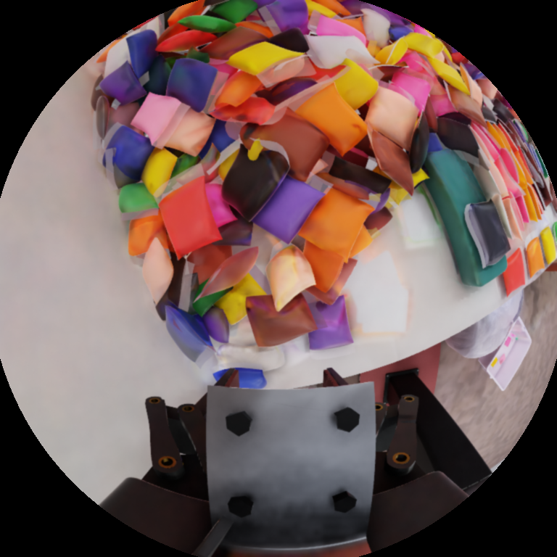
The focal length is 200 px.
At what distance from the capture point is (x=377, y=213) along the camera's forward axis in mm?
181

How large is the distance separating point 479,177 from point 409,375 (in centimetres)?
99.3

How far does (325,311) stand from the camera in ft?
0.650

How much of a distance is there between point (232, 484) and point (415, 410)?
3.38 inches

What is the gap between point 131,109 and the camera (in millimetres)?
124

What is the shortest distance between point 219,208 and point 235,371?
0.146 metres

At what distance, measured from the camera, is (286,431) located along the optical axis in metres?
0.024

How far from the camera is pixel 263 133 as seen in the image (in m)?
0.135

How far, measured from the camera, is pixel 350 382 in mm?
916

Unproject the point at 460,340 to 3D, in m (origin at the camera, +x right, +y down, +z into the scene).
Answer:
(0.791, 0.269, 0.579)

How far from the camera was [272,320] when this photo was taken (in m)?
0.184

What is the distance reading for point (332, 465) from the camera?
0.80 inches

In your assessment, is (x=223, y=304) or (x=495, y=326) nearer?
(x=223, y=304)

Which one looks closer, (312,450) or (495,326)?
(312,450)

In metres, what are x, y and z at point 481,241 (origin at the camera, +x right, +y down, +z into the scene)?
(0.207, -0.038, 0.126)

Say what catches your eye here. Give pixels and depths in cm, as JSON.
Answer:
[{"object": "black bag", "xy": [249, 196], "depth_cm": 15.4}, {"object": "red bag", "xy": [504, 274], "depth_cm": 14.1}, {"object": "peach bag", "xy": [285, 273], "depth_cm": 18.7}]

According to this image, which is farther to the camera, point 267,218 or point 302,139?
point 267,218

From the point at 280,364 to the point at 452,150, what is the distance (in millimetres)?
333
